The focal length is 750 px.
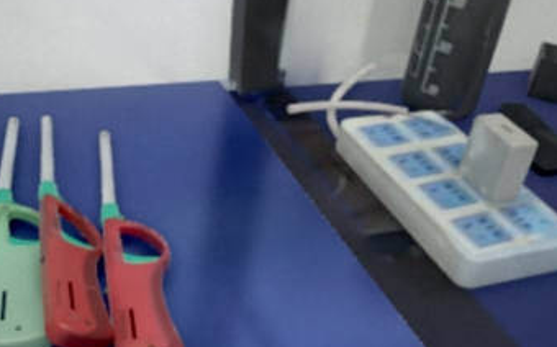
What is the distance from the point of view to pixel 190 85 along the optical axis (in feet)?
2.421

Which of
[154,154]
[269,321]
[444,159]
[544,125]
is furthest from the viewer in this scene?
[544,125]

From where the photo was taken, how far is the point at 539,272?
59.2cm

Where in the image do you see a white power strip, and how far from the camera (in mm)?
(475,247), 562 mm

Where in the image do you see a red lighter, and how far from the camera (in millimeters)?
[71,303], 421 millimeters

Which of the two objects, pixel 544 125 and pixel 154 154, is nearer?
pixel 154 154

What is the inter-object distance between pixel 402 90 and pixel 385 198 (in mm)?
209

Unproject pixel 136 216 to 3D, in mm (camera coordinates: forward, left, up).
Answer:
(548, 104, -32)

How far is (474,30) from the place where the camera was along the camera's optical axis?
739mm

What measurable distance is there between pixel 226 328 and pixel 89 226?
12.3cm

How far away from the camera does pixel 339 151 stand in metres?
0.706

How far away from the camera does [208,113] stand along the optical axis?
2.282ft

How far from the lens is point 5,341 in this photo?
0.408m

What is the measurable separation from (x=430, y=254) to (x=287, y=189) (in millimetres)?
124

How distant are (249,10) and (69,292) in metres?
0.357

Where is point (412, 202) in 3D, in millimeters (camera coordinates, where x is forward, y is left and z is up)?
(608, -107, -23)

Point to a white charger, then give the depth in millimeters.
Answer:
(508, 164), 596 millimeters

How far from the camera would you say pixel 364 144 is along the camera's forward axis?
0.671 meters

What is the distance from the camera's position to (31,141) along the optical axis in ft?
2.012

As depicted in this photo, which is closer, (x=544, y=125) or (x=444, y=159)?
(x=444, y=159)
